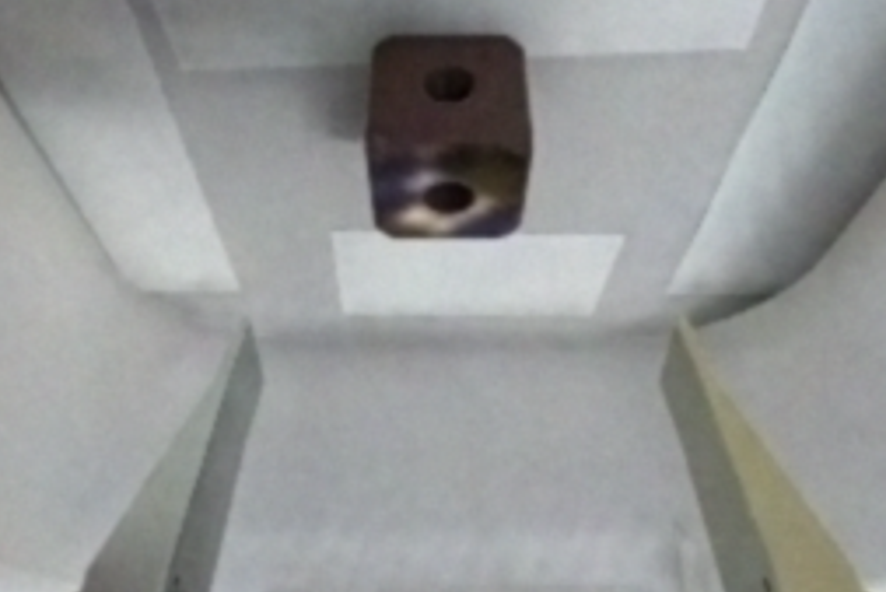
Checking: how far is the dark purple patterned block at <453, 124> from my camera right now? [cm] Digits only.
15.7
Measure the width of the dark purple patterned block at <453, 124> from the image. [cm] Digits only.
3.4
